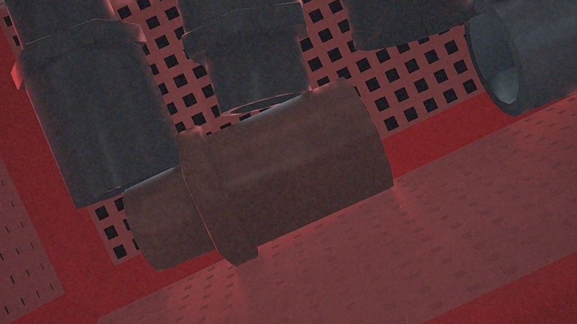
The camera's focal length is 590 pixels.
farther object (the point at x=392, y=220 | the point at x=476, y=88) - The point at x=476, y=88
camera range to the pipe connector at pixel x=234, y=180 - 17 cm
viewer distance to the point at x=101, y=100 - 17 cm
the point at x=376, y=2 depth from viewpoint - 18 cm
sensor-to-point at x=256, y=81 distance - 18 cm
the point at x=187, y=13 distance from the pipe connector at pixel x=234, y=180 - 5 cm
